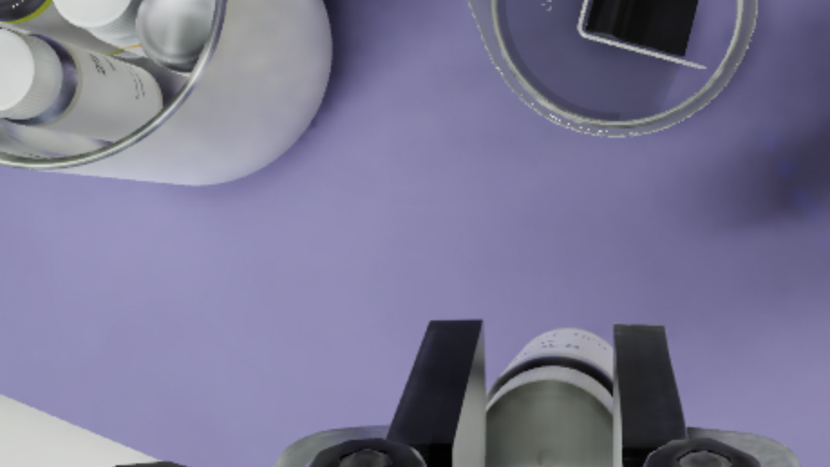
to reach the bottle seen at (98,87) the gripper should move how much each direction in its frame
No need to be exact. 5 in to the left, 1 in up and 6 in forward
